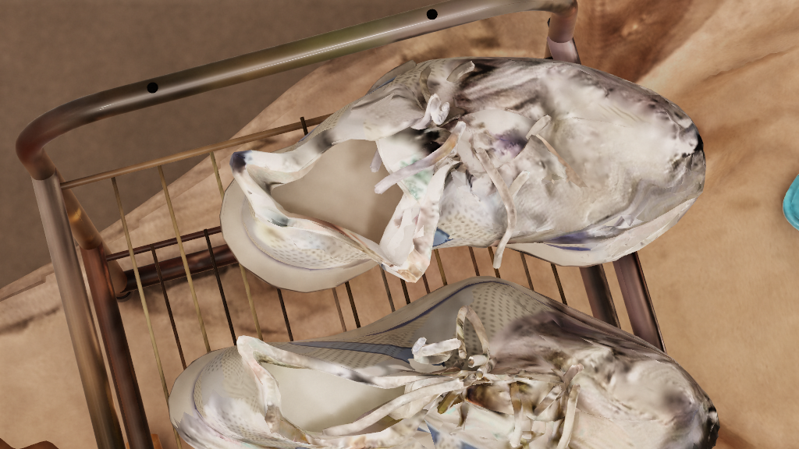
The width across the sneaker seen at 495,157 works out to 0.3 ft.
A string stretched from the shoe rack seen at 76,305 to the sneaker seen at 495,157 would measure 0.8 ft.
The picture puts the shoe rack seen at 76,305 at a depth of 4.4 ft.
